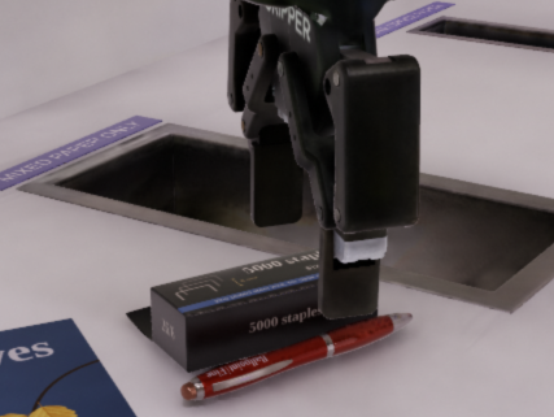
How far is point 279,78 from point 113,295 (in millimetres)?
250

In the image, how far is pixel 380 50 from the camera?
47.14 inches

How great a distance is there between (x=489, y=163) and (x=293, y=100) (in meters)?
0.443

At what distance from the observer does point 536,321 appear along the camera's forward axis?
692mm

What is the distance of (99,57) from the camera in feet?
3.635

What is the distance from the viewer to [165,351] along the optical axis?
0.656 metres

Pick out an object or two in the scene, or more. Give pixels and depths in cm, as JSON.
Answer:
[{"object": "red pen", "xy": [341, 339], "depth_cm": 65.0}]

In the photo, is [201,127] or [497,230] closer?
[497,230]

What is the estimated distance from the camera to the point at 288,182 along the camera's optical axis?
23.12 inches

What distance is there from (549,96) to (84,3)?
1.212 feet

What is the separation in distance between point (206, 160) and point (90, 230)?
0.591 feet

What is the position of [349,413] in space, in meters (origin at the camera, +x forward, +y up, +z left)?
(0.604, -0.092, -0.033)

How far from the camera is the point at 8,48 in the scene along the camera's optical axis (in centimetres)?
101.6

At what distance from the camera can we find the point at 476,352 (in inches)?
25.99

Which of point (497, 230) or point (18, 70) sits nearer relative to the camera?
point (497, 230)

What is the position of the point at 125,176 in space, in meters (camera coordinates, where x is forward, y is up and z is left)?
(0.945, 0.023, 0.106)

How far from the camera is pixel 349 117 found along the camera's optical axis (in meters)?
0.455
